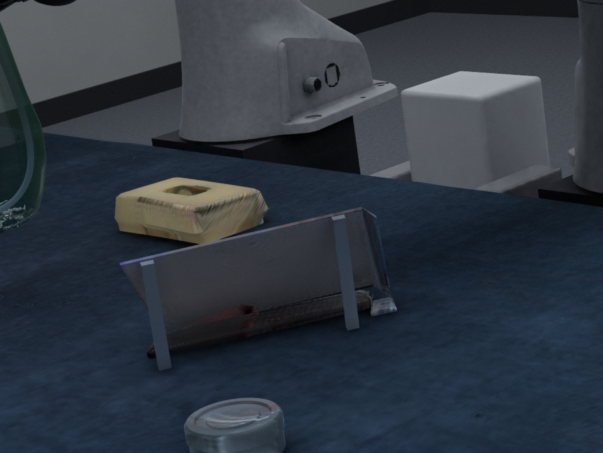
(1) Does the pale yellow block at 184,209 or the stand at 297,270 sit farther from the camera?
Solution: The pale yellow block.
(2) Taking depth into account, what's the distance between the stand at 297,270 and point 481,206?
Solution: 26.8 centimetres.
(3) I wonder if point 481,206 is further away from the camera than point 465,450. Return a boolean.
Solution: True
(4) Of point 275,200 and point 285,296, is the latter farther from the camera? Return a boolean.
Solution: False
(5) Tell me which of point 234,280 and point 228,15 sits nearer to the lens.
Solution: Point 234,280.
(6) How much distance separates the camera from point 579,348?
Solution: 104.4 centimetres.
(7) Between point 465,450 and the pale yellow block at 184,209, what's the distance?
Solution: 48.6 centimetres.
